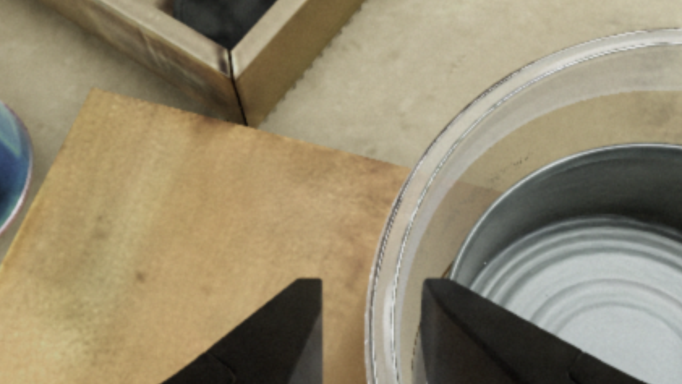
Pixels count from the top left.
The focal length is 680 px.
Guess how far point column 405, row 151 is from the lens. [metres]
about 0.219 m
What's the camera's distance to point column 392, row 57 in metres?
about 0.234 m
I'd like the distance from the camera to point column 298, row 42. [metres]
about 0.213 m
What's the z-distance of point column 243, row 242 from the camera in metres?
about 0.187 m
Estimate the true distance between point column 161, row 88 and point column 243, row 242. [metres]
about 0.076 m
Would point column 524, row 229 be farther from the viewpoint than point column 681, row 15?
no
